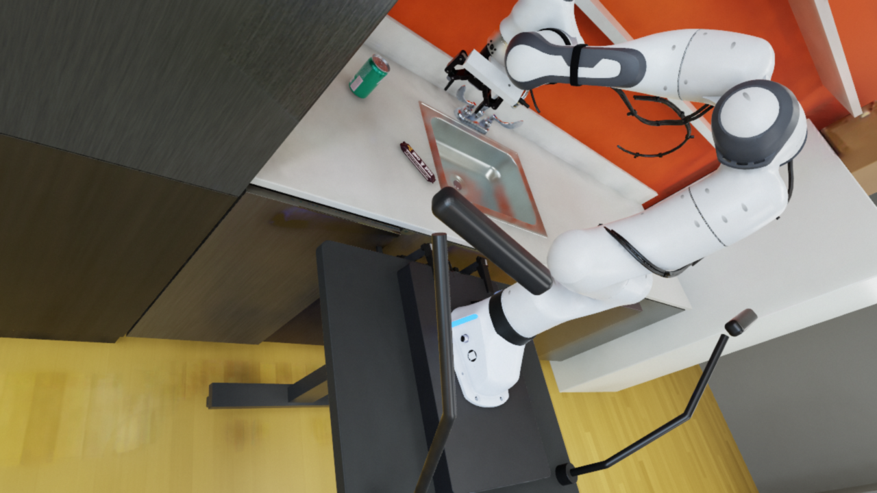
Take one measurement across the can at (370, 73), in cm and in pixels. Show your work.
Real span ≈ 11.3 cm
Edge pixels: (353, 93), (384, 59)
Apparent span = √((384 − 353)² + (93 − 59)²) = 46 px
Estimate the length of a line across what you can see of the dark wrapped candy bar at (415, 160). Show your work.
Real span ≈ 12.9 cm
Edge pixels: (401, 143), (434, 182)
Apparent span = √((434 − 401)² + (182 − 143)²) = 51 px
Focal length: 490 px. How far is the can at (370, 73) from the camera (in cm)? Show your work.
Distance = focal length × real span ÷ apparent span = 490 × 11.3 ÷ 46 = 120.4 cm
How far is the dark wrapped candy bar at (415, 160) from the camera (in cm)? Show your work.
Distance = focal length × real span ÷ apparent span = 490 × 12.9 ÷ 51 = 123.9 cm
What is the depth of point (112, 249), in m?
0.951
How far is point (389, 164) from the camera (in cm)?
118.0
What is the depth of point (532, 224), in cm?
160.3
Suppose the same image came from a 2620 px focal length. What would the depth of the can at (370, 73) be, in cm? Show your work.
Distance = focal length × real span ÷ apparent span = 2620 × 11.3 ÷ 46 = 643.6 cm
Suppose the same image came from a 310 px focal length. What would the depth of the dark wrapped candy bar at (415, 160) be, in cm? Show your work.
Distance = focal length × real span ÷ apparent span = 310 × 12.9 ÷ 51 = 78.4 cm
